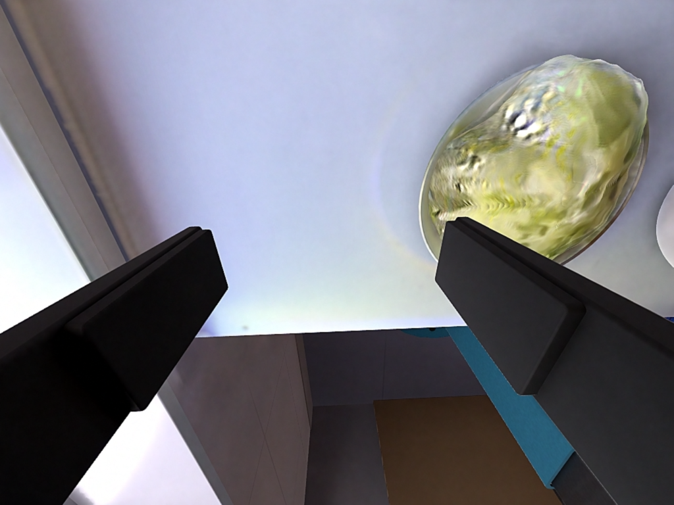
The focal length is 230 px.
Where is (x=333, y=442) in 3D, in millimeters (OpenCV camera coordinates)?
(-23, 1206, 1439)

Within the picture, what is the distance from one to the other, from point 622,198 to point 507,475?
5.752 feet

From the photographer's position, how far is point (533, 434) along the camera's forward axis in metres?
0.423

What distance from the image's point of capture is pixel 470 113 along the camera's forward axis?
0.175 meters

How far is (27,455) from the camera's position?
1.16 inches

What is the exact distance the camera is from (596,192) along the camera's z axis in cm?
16.7

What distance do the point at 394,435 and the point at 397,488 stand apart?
245 mm

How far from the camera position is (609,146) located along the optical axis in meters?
0.156

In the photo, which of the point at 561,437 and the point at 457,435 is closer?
the point at 561,437

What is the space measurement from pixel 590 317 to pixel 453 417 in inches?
77.26

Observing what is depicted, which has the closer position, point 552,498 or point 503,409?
point 503,409

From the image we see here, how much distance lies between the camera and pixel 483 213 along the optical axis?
187mm

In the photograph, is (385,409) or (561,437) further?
(385,409)

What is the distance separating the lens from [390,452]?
53.00 inches

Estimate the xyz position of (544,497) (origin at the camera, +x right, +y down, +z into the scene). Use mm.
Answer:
(1050, 1240, 1146)

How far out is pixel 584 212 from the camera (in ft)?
0.566

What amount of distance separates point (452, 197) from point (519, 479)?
1845mm

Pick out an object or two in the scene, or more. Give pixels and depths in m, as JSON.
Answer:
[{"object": "clear round dish", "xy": [465, 121], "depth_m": 0.179}]
